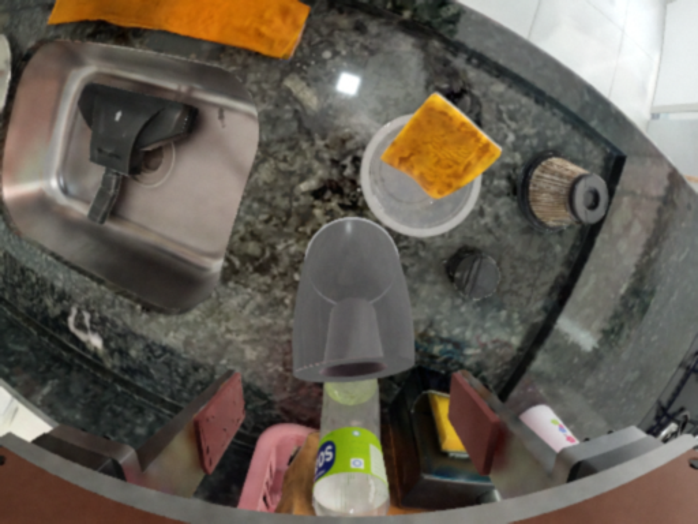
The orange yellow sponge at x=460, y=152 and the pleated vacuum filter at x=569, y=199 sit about 120 millimeters from each other.
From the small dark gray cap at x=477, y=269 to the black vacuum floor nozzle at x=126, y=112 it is 548 millimeters.
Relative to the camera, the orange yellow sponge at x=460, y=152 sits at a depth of 258 millimeters.
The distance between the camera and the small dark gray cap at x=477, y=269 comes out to 338 millimeters.
